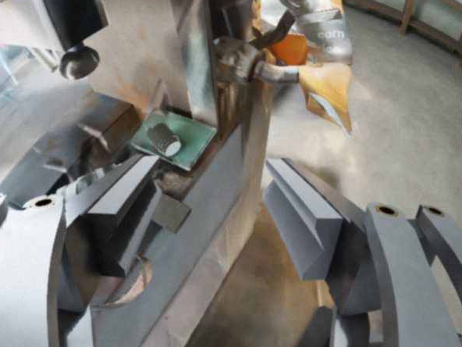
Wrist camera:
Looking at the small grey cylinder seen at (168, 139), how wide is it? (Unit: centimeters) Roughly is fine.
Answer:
3
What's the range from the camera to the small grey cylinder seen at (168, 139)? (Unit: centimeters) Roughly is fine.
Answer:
34
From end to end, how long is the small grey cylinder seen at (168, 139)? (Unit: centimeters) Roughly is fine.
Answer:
5
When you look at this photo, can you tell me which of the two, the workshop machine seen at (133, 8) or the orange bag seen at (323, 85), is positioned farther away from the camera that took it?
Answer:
orange bag
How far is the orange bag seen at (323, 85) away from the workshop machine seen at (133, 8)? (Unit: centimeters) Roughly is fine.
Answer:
37
